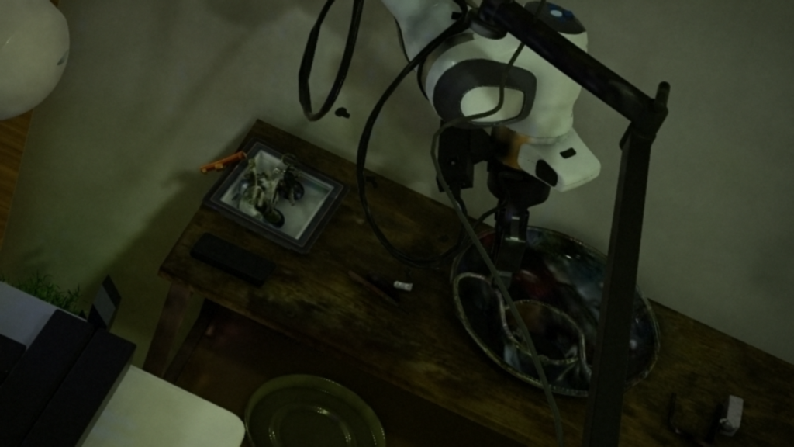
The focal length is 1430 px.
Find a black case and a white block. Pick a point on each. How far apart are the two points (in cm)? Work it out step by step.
Black case: pixel (209, 251), depth ≈ 167.0 cm
White block: pixel (729, 416), depth ≈ 176.4 cm
Offset across the image ≈ 66.0 cm
Depth offset = 176.4 - 167.0 = 9.4 cm
Straight-line distance = √(offset across the image² + depth offset²) = √(66.0² + 9.4²) = 66.7 cm
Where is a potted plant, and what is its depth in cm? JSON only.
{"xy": [60, 300], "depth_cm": 203.7}
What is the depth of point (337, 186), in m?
1.829
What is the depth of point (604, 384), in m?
0.989
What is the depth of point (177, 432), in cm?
135.5
